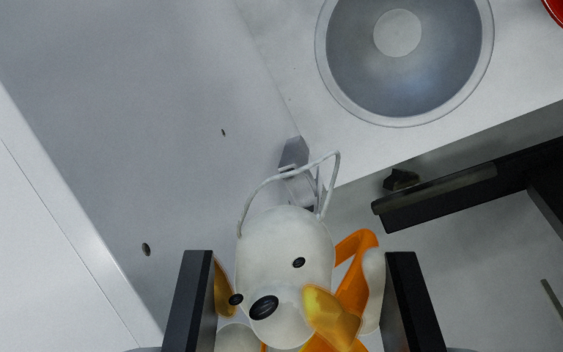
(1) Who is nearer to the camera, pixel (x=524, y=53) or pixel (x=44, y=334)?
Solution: It looks like pixel (x=44, y=334) is nearer.
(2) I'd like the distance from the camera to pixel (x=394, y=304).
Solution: 120 millimetres from the camera.
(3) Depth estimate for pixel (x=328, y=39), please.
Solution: I'd estimate 549 millimetres.
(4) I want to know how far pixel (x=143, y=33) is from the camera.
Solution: 299 millimetres from the camera.
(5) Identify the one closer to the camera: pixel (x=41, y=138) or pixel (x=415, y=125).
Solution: Pixel (x=41, y=138), I think.
